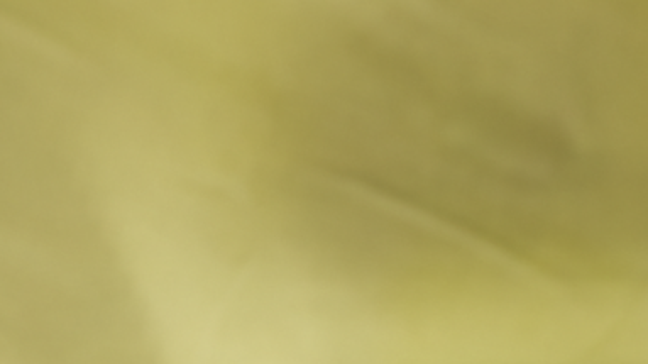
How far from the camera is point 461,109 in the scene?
0.320ft

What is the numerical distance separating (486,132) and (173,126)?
0.026 m

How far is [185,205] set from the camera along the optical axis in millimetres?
106

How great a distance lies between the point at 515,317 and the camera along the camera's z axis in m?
0.112

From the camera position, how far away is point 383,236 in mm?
107

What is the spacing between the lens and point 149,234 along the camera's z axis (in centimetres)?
10.9

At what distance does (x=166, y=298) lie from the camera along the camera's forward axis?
0.114 metres

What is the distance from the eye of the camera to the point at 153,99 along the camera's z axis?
9.9 centimetres

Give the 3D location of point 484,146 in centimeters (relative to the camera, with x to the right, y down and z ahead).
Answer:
(1.4, -0.3, 10.0)

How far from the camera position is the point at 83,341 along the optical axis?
118 mm

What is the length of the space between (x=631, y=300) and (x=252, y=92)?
0.041 meters

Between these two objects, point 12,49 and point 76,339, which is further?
point 76,339

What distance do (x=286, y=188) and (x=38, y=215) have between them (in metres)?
0.023

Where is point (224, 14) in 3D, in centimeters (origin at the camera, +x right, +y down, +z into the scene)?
(-0.8, -1.3, 9.3)

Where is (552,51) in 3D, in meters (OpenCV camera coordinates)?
(0.018, -0.010, 0.093)

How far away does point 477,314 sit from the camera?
0.368 feet

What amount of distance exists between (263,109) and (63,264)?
2.7cm

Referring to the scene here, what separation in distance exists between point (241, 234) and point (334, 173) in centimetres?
1.1
